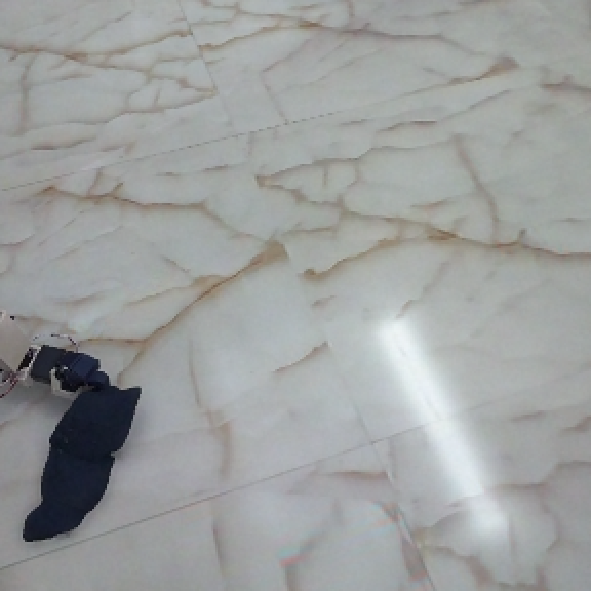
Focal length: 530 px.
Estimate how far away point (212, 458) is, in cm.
68.4
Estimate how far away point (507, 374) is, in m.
0.74
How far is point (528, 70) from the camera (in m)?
1.06
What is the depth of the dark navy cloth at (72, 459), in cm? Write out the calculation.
Real size ~ 8.4 cm
Edges: (49, 450), (110, 475)
Size in pixels = sqrt((110 - 49)**2 + (475 - 450)**2) = 66 px
Distance = focal length * real size / size in pixels = 530 * 8.4 / 66 = 67.5 cm
